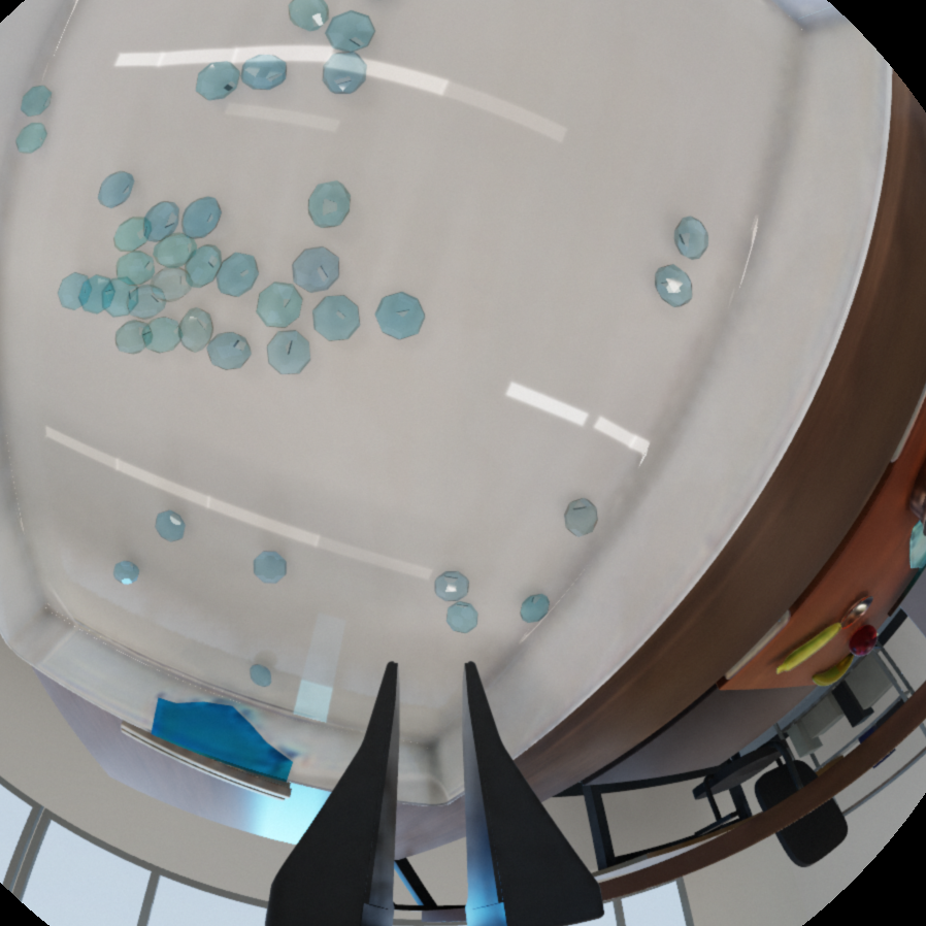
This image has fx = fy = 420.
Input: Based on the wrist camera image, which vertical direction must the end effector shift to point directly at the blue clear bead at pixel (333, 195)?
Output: Up.
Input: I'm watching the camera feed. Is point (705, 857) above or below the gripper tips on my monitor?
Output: Below.
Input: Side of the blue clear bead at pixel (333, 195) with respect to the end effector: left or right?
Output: Left.
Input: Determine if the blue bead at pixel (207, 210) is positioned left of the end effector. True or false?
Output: True.
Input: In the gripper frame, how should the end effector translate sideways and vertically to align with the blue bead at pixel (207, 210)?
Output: Left 51 mm / up 125 mm.
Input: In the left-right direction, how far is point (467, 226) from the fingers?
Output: Right 8 mm.
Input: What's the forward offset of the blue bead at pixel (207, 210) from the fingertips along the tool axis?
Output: 18 mm.
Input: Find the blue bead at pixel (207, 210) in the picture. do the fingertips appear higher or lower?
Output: Lower.
